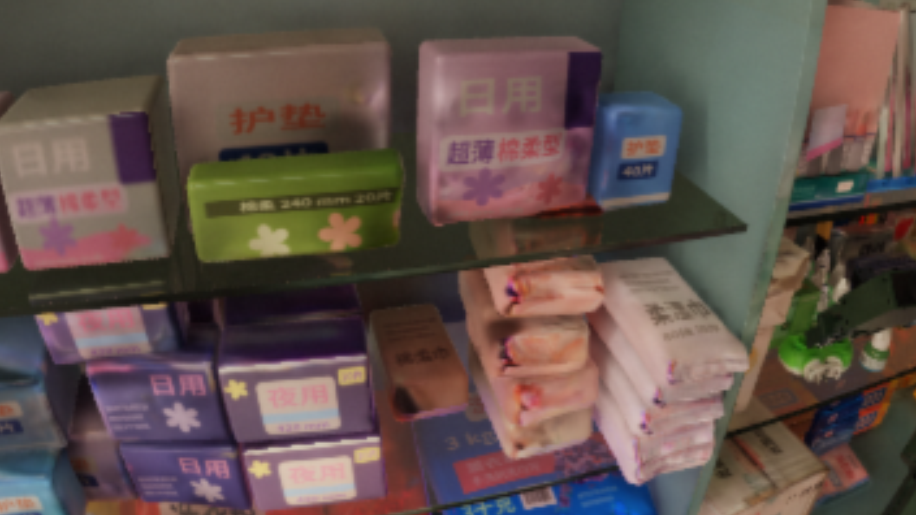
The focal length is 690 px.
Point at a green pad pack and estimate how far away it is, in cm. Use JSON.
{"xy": [344, 206], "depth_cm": 52.2}
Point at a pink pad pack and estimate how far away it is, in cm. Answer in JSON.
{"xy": [469, 144], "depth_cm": 56.0}
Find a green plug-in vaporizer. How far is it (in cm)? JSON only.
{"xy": [813, 368], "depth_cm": 83.7}
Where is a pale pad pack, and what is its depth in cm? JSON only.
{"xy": [308, 74], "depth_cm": 51.7}
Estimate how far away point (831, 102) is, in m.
0.625
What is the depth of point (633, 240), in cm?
58.8
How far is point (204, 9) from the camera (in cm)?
66.1
